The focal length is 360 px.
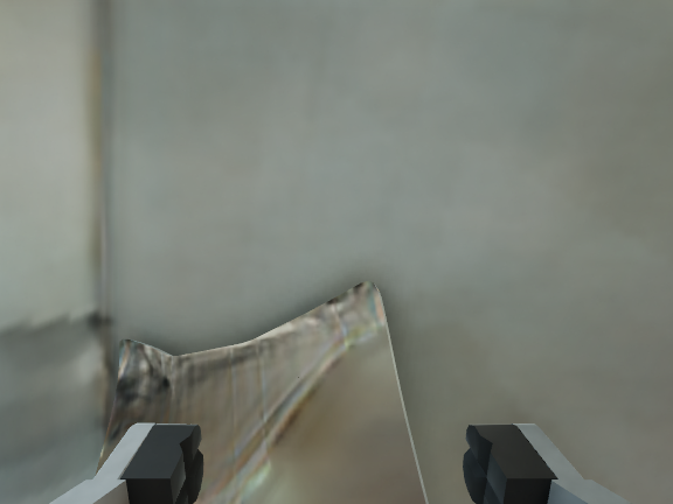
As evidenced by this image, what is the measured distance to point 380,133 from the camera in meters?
0.116

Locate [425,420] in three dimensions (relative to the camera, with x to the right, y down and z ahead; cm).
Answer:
(3.3, 6.4, 13.8)

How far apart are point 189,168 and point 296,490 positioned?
117mm

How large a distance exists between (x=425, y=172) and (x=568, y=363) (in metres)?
0.078

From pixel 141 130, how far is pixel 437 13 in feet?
0.358

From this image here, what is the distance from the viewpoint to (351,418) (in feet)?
0.363

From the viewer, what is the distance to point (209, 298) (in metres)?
0.144

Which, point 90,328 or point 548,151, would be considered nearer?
point 548,151

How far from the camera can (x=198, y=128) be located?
12.8cm

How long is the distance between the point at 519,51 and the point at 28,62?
5.79 inches

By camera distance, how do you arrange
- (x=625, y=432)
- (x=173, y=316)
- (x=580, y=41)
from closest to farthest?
(x=580, y=41) → (x=625, y=432) → (x=173, y=316)

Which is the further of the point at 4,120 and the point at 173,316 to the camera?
the point at 173,316

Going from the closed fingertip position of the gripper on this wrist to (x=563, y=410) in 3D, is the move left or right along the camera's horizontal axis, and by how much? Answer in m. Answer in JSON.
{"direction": "right", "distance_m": 0.077}

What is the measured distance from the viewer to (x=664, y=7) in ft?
0.315

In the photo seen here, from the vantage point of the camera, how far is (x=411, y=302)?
0.128m

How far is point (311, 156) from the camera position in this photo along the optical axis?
0.122m

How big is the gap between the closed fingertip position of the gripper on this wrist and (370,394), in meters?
0.025

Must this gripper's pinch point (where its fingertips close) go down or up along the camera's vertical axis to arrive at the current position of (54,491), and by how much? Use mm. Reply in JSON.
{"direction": "down", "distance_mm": 62}

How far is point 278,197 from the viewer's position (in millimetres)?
128

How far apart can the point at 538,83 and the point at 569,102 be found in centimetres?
1.0

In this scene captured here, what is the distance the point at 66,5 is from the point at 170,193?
0.220 feet

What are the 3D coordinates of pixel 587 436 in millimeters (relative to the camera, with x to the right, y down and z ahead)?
(84, 63, 127)

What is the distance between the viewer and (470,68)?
0.352ft

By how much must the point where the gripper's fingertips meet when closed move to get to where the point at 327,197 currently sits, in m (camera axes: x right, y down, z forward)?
(-0.002, -0.066, 0.037)

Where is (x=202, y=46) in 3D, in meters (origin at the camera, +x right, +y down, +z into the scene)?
(-0.046, -0.071, 0.120)

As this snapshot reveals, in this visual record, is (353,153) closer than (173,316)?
Yes

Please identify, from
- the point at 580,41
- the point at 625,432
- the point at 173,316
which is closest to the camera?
the point at 580,41
